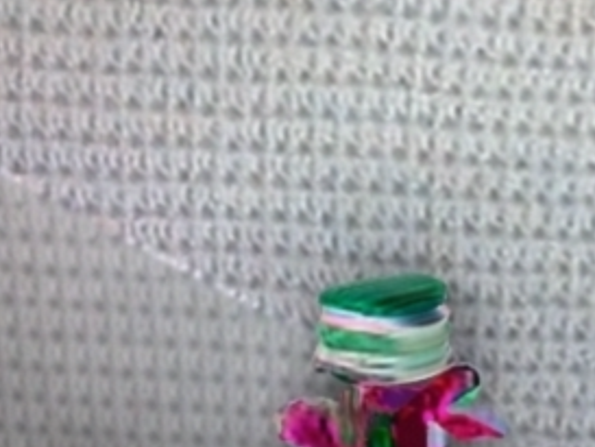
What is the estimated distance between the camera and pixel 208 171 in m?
0.24

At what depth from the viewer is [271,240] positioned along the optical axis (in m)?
0.24

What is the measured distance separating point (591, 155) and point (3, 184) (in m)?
0.19

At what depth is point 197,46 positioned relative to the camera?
0.767ft

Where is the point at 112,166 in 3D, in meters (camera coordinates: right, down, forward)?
(-0.058, -0.019, 0.246)

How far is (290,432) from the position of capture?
9.47 inches

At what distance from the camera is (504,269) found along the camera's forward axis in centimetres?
22.4

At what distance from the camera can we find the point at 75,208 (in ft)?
0.82

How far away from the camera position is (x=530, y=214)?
0.721 feet

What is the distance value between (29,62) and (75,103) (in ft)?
0.06

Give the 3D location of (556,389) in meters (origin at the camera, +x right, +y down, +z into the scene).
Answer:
(0.089, 0.057, 0.227)

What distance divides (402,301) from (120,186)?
4.15 inches

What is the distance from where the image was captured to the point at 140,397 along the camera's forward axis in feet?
0.84

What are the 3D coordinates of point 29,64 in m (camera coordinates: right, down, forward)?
(-0.083, -0.051, 0.246)

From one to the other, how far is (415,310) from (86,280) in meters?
0.12

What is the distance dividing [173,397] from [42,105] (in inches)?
4.18

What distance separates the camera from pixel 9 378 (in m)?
0.27
